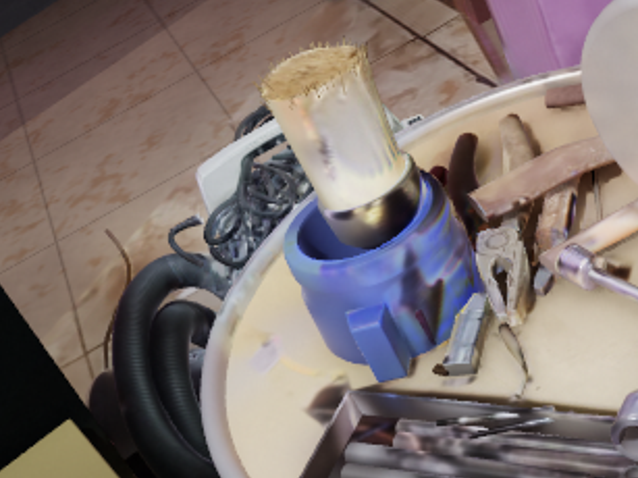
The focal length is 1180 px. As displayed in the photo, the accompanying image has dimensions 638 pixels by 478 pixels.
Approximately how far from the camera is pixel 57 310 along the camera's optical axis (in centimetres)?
198.5

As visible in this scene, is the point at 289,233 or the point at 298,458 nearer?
the point at 298,458

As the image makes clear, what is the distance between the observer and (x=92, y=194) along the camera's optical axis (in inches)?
89.95

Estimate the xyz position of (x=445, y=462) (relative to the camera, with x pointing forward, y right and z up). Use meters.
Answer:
(0.526, 0.056, -0.099)

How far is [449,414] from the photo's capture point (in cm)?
55.4

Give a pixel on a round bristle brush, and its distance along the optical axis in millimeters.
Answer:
(325, 123), 571 millimeters

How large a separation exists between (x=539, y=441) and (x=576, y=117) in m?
0.272

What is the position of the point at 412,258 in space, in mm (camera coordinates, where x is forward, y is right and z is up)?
(586, 46, -10)

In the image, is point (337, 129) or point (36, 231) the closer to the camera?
point (337, 129)

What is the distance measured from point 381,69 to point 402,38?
0.106 m

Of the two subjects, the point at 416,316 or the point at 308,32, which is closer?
the point at 416,316

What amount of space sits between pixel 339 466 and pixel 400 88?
1605 mm

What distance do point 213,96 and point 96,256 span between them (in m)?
0.501

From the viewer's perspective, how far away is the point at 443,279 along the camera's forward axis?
599mm

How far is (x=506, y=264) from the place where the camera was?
0.620m

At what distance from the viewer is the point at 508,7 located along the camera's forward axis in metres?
1.654

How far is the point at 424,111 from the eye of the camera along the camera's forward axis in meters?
2.020

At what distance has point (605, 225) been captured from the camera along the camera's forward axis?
613mm
